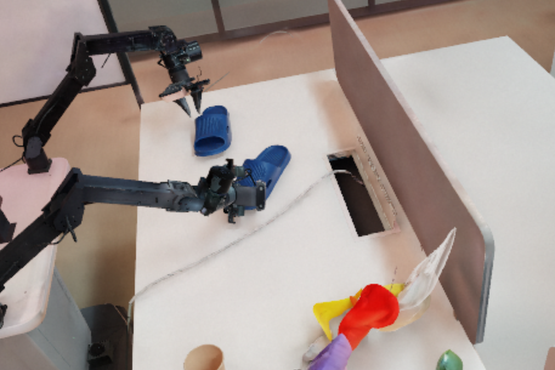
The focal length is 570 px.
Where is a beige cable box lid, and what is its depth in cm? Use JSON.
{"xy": [368, 168], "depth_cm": 161.7}
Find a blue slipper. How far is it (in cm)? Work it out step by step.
Location: (213, 137)
Endpoints: (195, 131), (231, 131)
Apparent span = 231 - 195 = 36 px
Physical span ≈ 11.2 cm
Depth = focal length × physical span / apparent span = 570 × 11.2 / 36 = 177.3 cm
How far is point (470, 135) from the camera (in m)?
1.75
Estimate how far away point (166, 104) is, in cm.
201.0
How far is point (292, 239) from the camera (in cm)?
146.1
